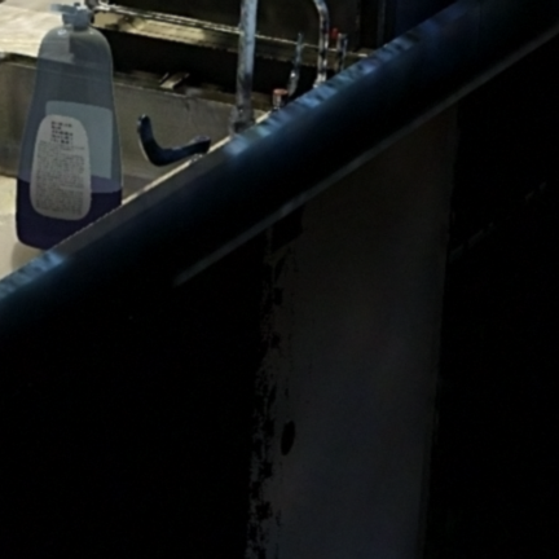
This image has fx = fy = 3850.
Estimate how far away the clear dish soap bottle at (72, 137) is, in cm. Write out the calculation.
True span ≈ 10.3 cm
Edge pixels: (21, 137), (120, 137)
Span in the image = 120 - 21 = 99 px
Distance from the camera = focal length · true span / span in the image = 3850 · 10.3 / 99 = 400.6 cm
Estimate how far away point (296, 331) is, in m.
4.339
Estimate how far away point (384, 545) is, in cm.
474.1
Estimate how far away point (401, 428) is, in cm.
471.3
